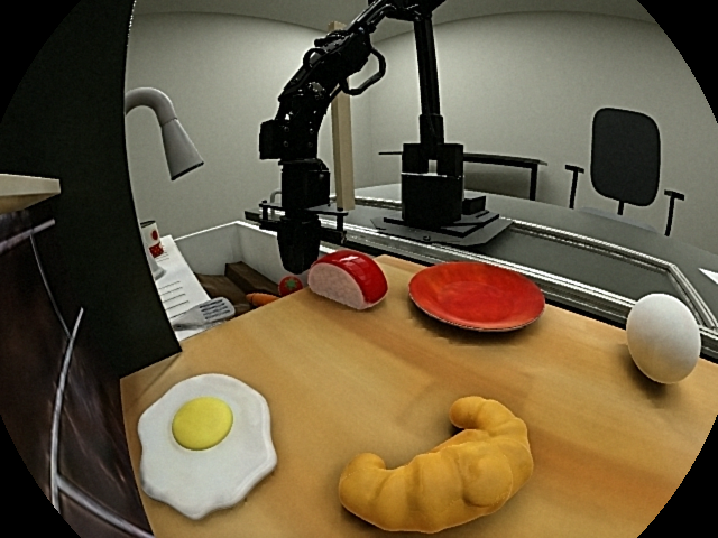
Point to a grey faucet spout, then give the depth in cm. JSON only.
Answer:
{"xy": [177, 151], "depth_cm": 20.1}

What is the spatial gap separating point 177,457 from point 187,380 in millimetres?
44

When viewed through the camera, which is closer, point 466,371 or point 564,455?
point 564,455

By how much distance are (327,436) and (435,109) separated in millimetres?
392

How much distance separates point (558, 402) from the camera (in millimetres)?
84

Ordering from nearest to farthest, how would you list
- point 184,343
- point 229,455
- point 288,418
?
point 229,455
point 288,418
point 184,343

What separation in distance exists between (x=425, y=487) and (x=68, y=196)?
17.2cm

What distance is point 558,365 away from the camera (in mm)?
104

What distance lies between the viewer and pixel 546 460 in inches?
2.44

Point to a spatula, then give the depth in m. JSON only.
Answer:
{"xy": [202, 316], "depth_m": 0.156}

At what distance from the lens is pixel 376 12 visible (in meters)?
0.206

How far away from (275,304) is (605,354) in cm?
21.5

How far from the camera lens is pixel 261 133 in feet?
0.656

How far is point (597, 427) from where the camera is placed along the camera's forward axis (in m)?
0.065

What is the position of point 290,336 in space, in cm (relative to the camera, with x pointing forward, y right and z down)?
(14.4, -3.9, 3.8)

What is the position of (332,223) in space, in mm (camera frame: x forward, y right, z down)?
(457, -46, -79)

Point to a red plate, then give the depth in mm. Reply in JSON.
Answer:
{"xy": [452, 290], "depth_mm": 182}

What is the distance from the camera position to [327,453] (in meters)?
0.079

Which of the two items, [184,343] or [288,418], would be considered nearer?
[288,418]

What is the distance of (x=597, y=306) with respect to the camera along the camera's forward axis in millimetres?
187

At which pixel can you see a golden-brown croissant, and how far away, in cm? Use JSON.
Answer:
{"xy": [470, 469], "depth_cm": 4.9}

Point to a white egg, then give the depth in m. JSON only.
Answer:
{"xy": [652, 313], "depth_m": 0.073}
